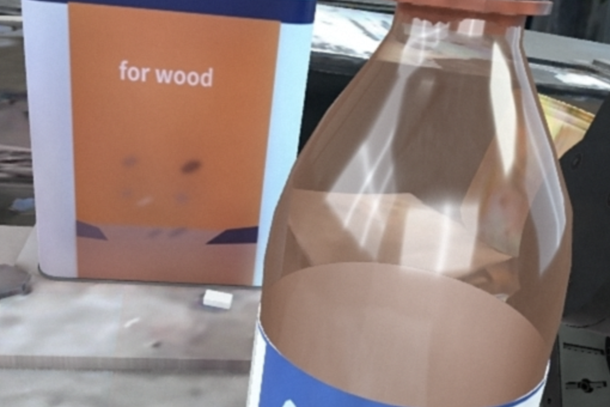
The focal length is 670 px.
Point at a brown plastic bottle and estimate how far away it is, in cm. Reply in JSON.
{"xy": [429, 165], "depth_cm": 12.0}
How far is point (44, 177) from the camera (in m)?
0.445
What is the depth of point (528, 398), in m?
0.138
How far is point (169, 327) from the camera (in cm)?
45.4
